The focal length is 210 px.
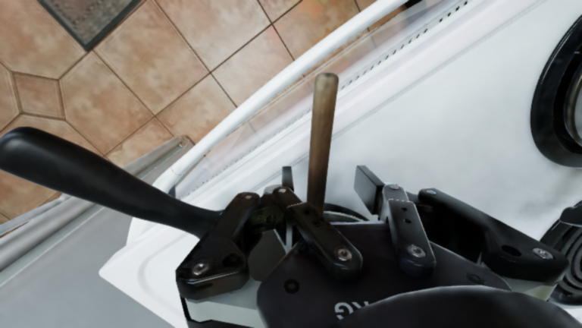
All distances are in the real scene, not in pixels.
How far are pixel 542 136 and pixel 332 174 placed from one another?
0.229 meters

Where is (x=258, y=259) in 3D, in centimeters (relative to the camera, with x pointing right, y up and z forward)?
(-3.9, -11.2, 25.1)

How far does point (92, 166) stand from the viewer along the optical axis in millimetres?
122

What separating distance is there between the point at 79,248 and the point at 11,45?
1.116m

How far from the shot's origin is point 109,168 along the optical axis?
0.426ft

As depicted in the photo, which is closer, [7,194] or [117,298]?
[117,298]

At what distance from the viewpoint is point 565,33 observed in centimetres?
19.7

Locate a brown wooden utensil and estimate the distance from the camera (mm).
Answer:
(320,129), 144 mm

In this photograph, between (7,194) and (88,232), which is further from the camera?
(7,194)

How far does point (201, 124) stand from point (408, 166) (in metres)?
1.037

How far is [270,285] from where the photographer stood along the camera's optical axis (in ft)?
0.224

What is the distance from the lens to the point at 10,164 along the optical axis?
10.6 cm

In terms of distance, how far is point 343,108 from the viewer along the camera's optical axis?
0.670 ft

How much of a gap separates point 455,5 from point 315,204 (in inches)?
12.15

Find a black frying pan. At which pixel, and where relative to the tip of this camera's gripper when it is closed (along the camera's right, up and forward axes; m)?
(64, 172), offset (-0.148, 0.004, -0.057)

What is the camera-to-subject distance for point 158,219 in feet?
0.491

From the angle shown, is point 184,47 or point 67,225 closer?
point 67,225

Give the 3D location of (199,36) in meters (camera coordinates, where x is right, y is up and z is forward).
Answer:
(-0.403, 0.563, 0.938)

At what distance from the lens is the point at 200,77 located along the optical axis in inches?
39.25
